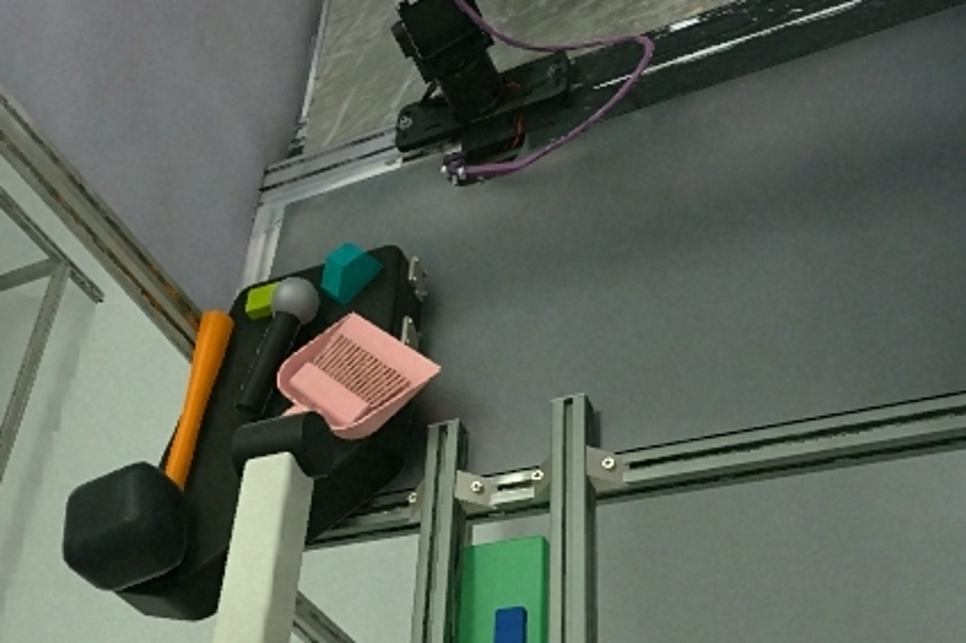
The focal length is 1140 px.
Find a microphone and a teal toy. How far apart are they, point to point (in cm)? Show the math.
Microphone: at (280, 332), depth ≈ 108.8 cm
Teal toy: at (348, 262), depth ≈ 108.9 cm
Difference across the image ≈ 9.4 cm
Depth difference = 108.9 - 108.8 = 0.1 cm
Total distance = sqrt(difference across the image^2 + depth difference^2) = sqrt(9.4^2 + 0.1^2) = 9.4 cm
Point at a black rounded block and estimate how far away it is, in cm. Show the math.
Pixel: (128, 530)
Opposite edges: (61, 550), (185, 504)
Size in the image = sqrt((185 - 61)^2 + (550 - 504)^2) = 132 px
True size ≈ 11.7 cm
Depth = focal length * true size / size in the image = 1140 * 11.7 / 132 = 101.0 cm
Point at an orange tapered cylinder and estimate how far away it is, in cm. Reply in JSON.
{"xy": [210, 344], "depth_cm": 113.7}
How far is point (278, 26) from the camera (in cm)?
153.9
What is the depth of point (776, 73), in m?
1.084
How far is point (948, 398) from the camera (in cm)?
82.6
